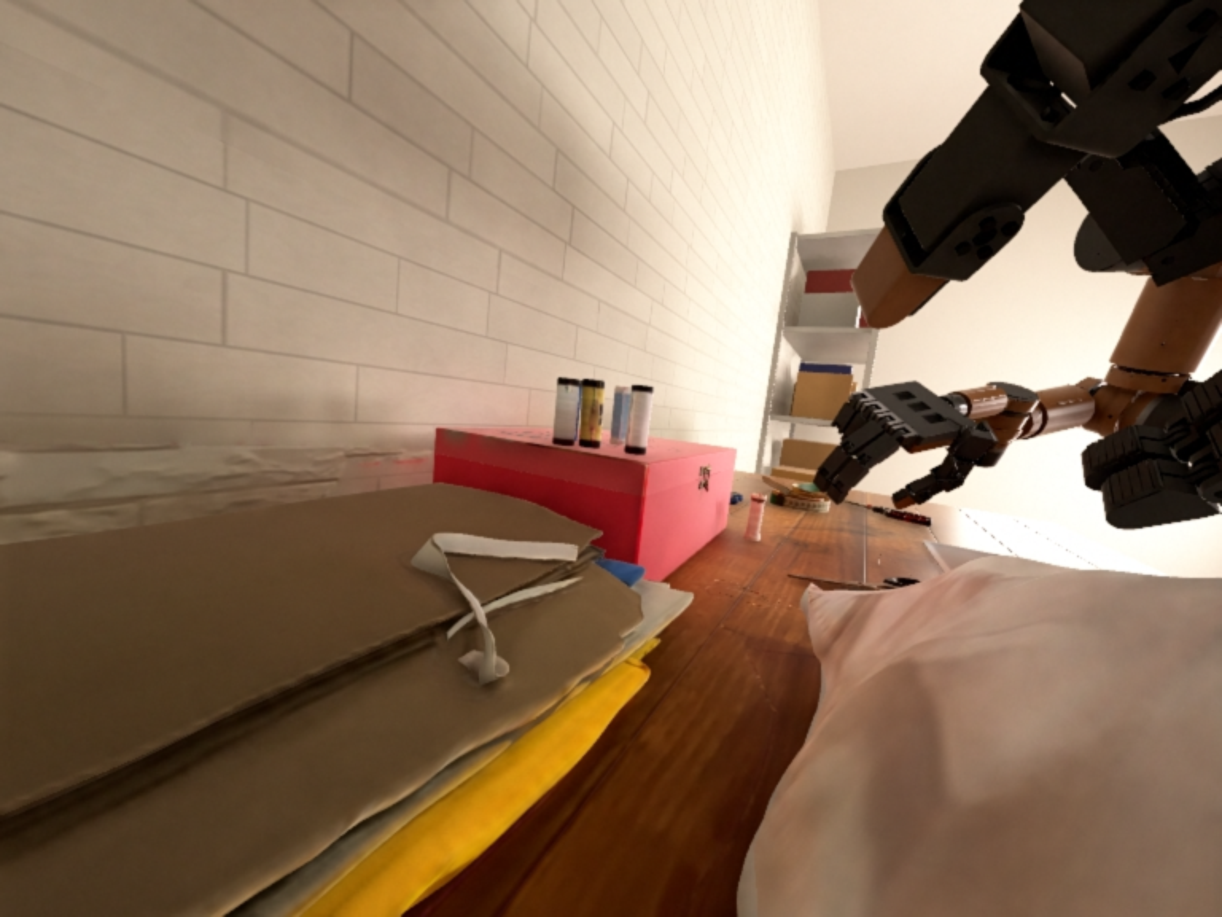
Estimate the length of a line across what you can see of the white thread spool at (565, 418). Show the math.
Physical size ≈ 5.4 cm
Edges: (563, 445), (568, 379)
Size in the image = √((568 - 563)² + (445 - 379)²) = 66 px
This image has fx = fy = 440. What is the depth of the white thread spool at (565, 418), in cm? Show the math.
Depth = focal length · physical size / size in the image = 440 · 5.4 / 66 = 36.0 cm
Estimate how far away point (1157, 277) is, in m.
0.190
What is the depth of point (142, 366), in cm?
30.0
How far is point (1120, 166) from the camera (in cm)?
18.1
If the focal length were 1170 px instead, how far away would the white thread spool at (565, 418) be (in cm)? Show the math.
Depth = focal length · physical size / size in the image = 1170 · 5.4 / 66 = 95.7 cm
